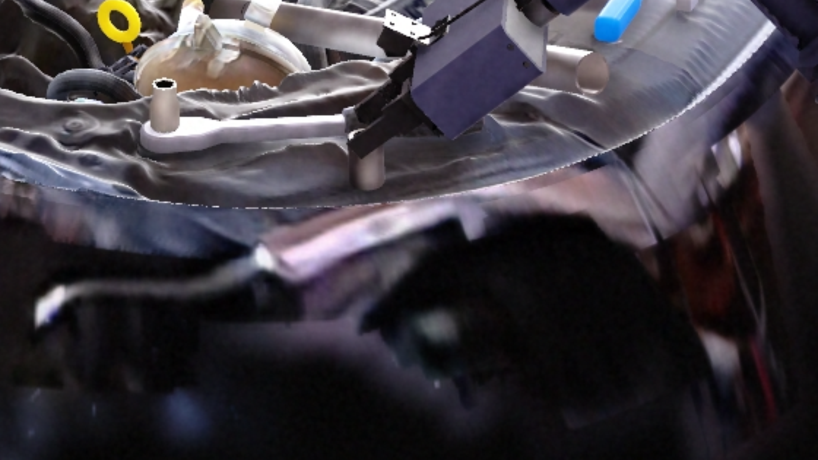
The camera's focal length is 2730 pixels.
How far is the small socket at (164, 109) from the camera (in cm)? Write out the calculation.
Actual size ~ 3.9 cm
Opposite edges: (164, 79), (164, 132)
Apparent size = 132 - 79 = 53 px
Depth = focal length * actual size / apparent size = 2730 * 3.9 / 53 = 200.9 cm
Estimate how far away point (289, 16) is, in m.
2.320
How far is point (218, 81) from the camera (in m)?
2.199
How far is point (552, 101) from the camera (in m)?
2.102
